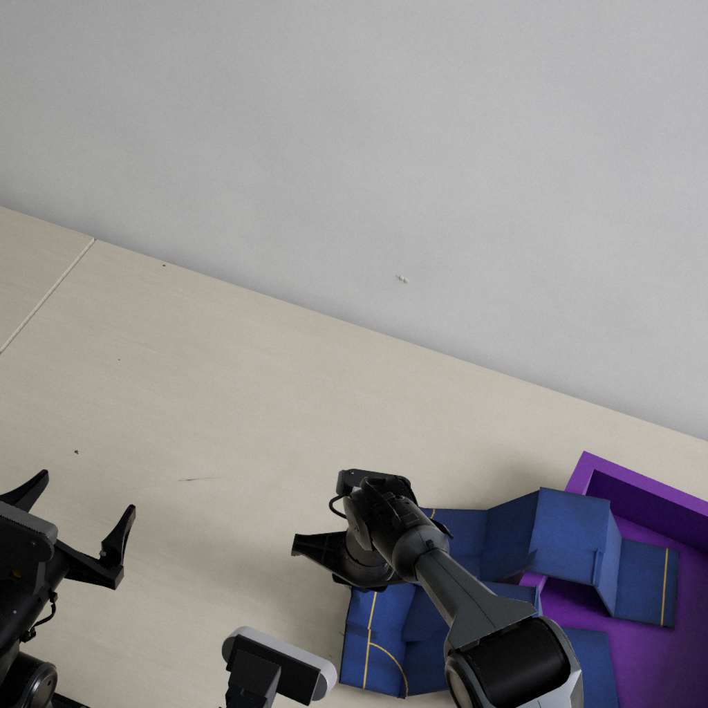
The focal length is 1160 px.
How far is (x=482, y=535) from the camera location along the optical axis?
149.2cm

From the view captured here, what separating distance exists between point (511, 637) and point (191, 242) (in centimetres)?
98.9

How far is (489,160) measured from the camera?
1.436 meters

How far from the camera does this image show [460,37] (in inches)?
52.29

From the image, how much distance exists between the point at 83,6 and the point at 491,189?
58.7 cm

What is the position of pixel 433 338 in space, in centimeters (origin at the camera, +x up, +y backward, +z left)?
(2.3, -170.9, -11.7)

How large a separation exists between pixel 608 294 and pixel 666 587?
38.0cm

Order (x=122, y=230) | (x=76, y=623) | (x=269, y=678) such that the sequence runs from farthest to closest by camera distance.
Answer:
1. (x=122, y=230)
2. (x=76, y=623)
3. (x=269, y=678)

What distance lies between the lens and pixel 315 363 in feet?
5.578

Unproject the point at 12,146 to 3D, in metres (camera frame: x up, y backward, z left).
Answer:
(0.319, -1.780, 0.525)

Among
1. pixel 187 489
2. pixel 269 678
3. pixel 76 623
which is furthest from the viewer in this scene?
pixel 187 489

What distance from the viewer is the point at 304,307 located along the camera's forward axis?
5.823 ft

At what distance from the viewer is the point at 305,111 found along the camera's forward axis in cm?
149.8

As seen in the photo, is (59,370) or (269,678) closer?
(269,678)

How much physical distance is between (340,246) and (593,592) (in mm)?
586

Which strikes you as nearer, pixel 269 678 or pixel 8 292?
pixel 269 678

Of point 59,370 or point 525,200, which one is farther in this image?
point 59,370

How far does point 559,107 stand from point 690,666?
68.5cm

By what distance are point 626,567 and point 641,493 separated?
9.6 cm

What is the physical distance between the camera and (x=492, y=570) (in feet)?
4.660

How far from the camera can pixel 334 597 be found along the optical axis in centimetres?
144.7

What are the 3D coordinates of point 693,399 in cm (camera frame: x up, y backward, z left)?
(-6.2, -158.6, -46.5)

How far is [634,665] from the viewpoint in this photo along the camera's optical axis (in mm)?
1396
